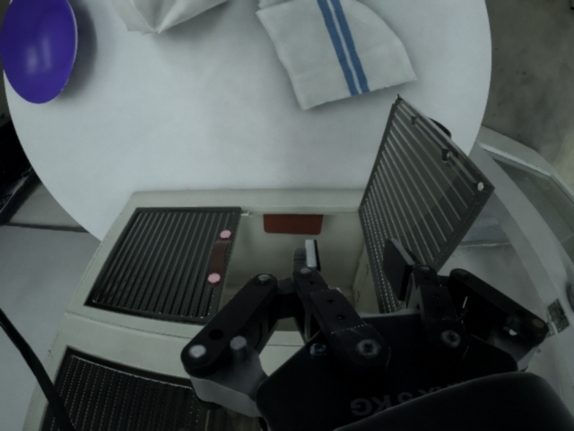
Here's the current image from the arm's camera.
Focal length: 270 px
### From the camera's point of view, is point (272, 285) or the reddish-brown block located at (303, 225) farther away?
The reddish-brown block located at (303, 225).

### From the camera's point of view, is the white towel located at (323, 53) or point (333, 141) farther away?
Point (333, 141).

### From the camera's point of view, is point (216, 47) or point (256, 99) farther away?
Point (256, 99).

### Quick check: how far is the white towel located at (323, 53) from the reddish-brown block located at (303, 225)? No need to be exact.
11 inches.

### Depth reading at the purple dish located at (47, 45)? No need to be exact.
10 inches.

### Tell me how far it is between the purple dish located at (47, 45) and point (189, 143). No need to be exact.
13 inches.

### So how far is point (333, 141) from point (256, 99)? No need to be exact.
5 inches.

### How far is point (116, 122) from where the picture was taken? No need to be exact.
15 inches.

